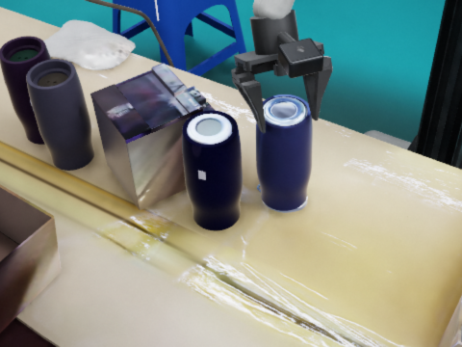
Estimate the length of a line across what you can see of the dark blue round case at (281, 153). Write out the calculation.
Real span ~ 7.7 cm
Edge pixels: (256, 153), (311, 153)
Span in the image = 311 - 256 = 55 px
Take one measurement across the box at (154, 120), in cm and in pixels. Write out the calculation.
Real span ~ 18.9 cm
Edge pixels: (135, 76), (183, 189)
Span in the image = sqrt((183 - 135)**2 + (189 - 76)**2) = 123 px
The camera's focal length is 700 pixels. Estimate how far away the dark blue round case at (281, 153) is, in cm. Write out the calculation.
Distance = focal length * real span / span in the image = 700 * 7.7 / 55 = 98.0 cm
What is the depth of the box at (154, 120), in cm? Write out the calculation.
Distance = focal length * real span / span in the image = 700 * 18.9 / 123 = 107.6 cm
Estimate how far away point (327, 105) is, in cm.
232.3
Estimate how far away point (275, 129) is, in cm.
92.0
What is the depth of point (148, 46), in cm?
264.1
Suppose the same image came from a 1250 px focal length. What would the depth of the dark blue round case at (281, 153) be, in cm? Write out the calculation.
Distance = focal length * real span / span in the image = 1250 * 7.7 / 55 = 175.0 cm
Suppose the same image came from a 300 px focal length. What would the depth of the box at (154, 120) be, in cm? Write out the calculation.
Distance = focal length * real span / span in the image = 300 * 18.9 / 123 = 46.1 cm
